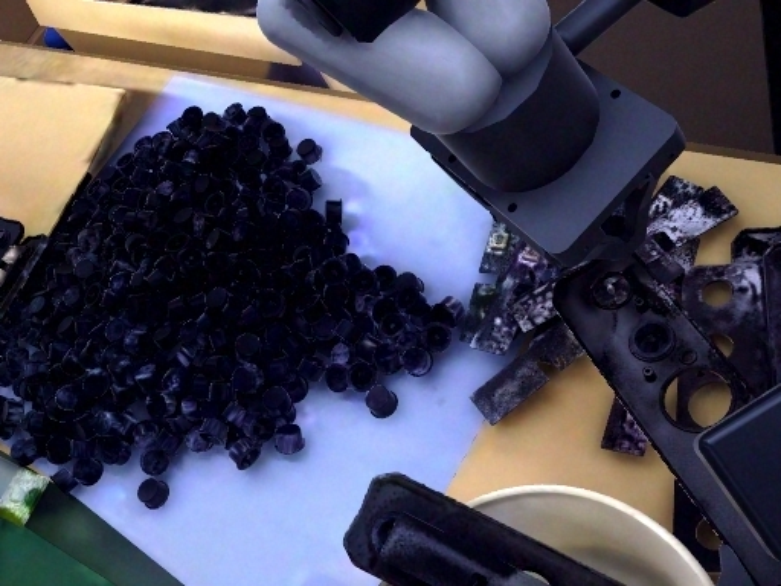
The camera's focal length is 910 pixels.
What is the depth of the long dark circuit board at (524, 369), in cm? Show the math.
Real size ~ 2.5 cm
Edge pixels: (515, 358), (539, 388)
Size in the image = sqrt((539 - 515)**2 + (388 - 358)**2) = 38 px
Depth = focal length * real size / size in the image = 910 * 2.5 / 38 = 59.9 cm
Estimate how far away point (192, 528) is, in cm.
61.8
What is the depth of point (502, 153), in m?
0.325
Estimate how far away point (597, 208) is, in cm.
32.9
